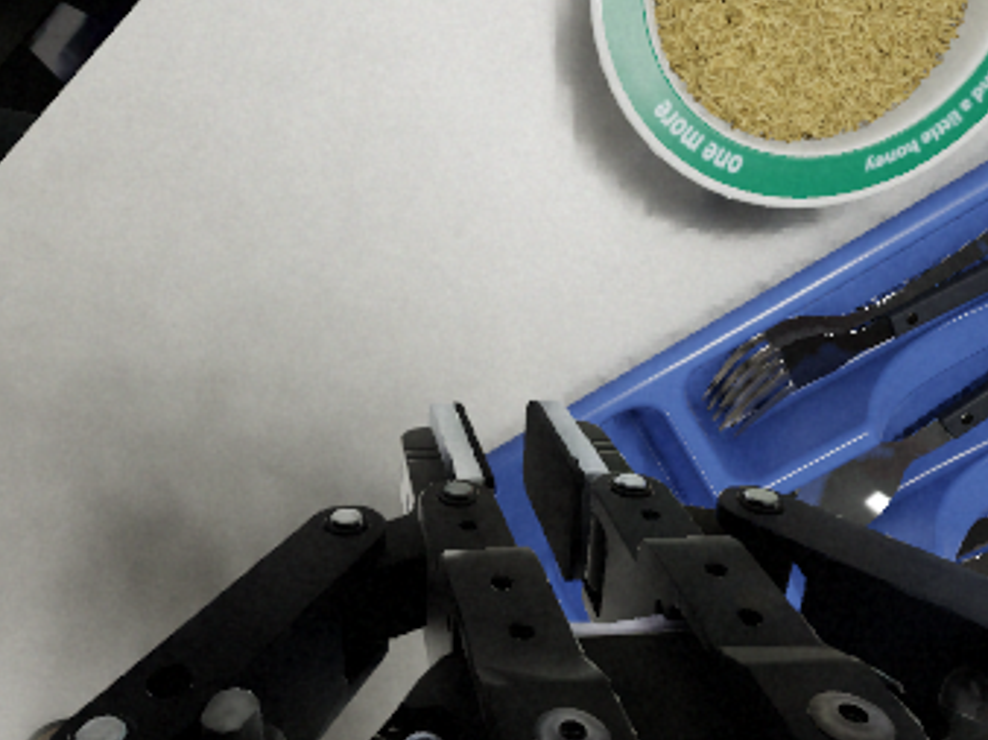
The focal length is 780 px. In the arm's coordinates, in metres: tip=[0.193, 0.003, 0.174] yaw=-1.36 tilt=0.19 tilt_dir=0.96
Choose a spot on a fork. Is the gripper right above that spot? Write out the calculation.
Fork: at (825, 352)
Spot straight below the gripper: (464, 310)
Error right in the picture ≈ 0.161 m
Error up in the picture ≈ -0.019 m
Picture right, in the arm's axes = (cos(yaw), sin(yaw)) = (cos(-1.36), sin(-1.36)) = (0.209, -0.978)
Picture up, in the arm's axes = (-sin(yaw), cos(yaw)) = (0.978, 0.209)
Move = error right · picture right + error up · picture up = 0.161 · (0.209, -0.978) + (-0.019) · (0.978, 0.209) = (0.015, -0.161) m
Target = tip + move = (0.193, 0.003) + (0.015, -0.161) = (0.208, -0.158) m
Length of the move = √(0.015² + (-0.161)²) = 0.162 m
Lined up (within 0.02 m)? 0.162 ≥ 0.02, so no
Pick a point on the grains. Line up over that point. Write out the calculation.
Grains: at (697, 24)
Spot straight below the gripper: (464, 310)
Error right in the picture ≈ 0.085 m
Error up in the picture ≈ 0.113 m
Picture right, in the arm's axes = (cos(yaw), sin(yaw)) = (cos(-1.36), sin(-1.36)) = (0.209, -0.978)
Picture up, in the arm's axes = (-sin(yaw), cos(yaw)) = (0.978, 0.209)
Move = error right · picture right + error up · picture up = 0.085 · (0.209, -0.978) + 0.113 · (0.978, 0.209) = (0.128, -0.060) m
Target = tip + move = (0.193, 0.003) + (0.128, -0.060) = (0.321, -0.057) m
Length of the move = √(0.128² + (-0.060)²) = 0.141 m
Lined up to begin with (within 0.02 m)? 0.141 ≥ 0.02, so no
